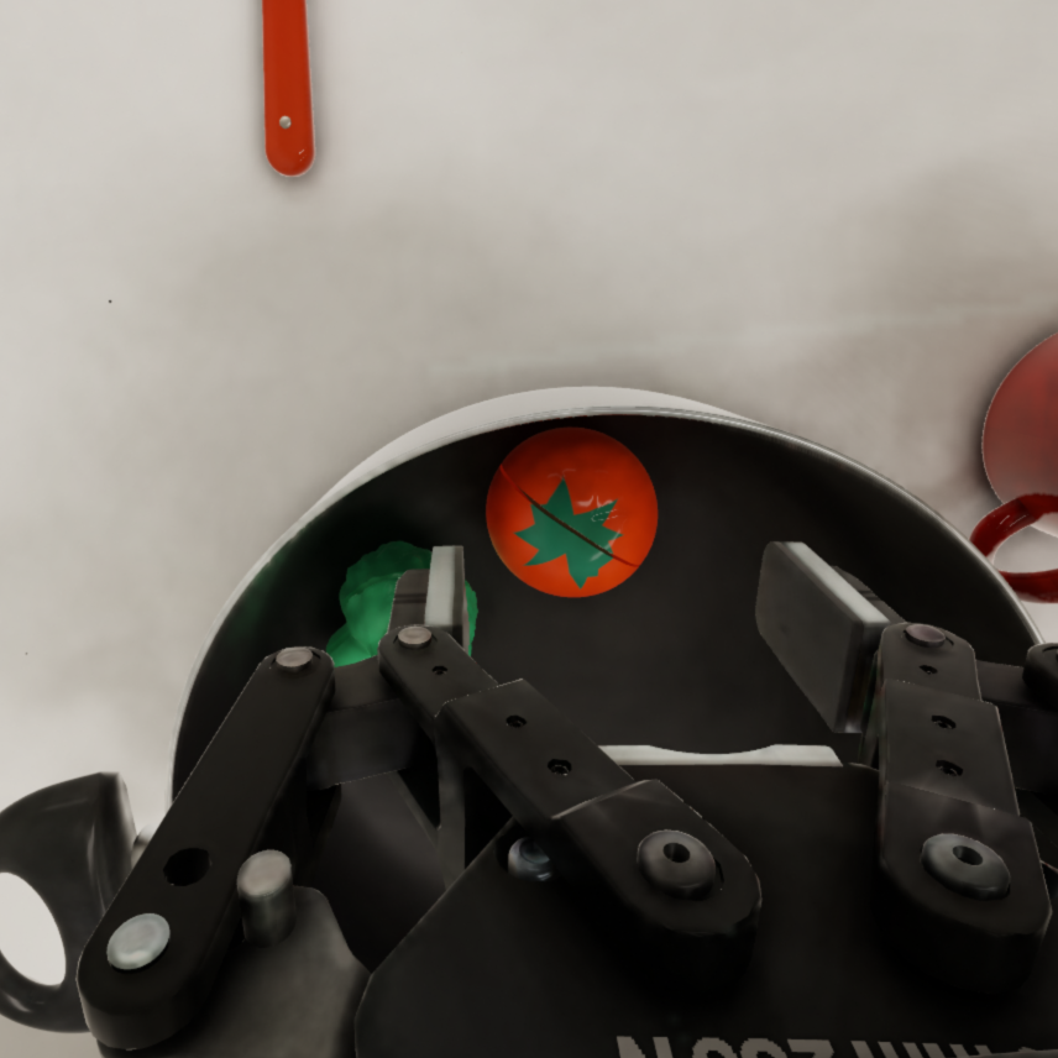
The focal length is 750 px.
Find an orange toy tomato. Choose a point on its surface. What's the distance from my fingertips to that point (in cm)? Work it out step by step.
Where the fingertips would meet: at (603, 571), depth ≈ 16.9 cm
Orange toy tomato: at (571, 530), depth ≈ 24.4 cm
Ahead = object depth - fingertip depth = 24.4 - 16.9 = 7.5 cm
Right of the fingertips ≈ 0.7 cm
Down from the fingertips ≈ -0.6 cm
Straight-line distance = √(ahead² + right² + down²) = √(7.5² + 0.7² + (-0.6)²) = 7.6 cm
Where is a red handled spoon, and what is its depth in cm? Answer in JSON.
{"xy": [287, 42], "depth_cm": 25.3}
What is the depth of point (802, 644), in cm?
14.2
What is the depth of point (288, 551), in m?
0.254
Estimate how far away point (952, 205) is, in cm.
25.8
